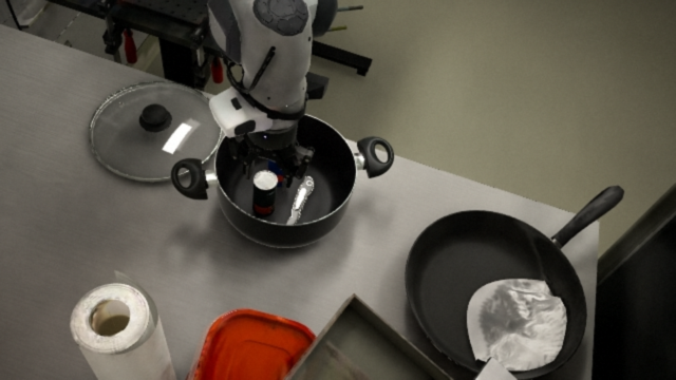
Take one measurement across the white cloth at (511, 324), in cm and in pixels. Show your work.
True size ~ 16.8 cm
Edge pixels: (466, 324), (565, 324)
Size in the image = 565 - 466 = 99 px
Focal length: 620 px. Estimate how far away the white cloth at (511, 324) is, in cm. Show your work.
Depth = focal length * true size / size in the image = 620 * 16.8 / 99 = 105.2 cm
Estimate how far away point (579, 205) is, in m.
2.405
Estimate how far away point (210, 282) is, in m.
1.022
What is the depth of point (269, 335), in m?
0.782
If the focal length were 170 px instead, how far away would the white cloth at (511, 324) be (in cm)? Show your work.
Depth = focal length * true size / size in the image = 170 * 16.8 / 99 = 28.8 cm
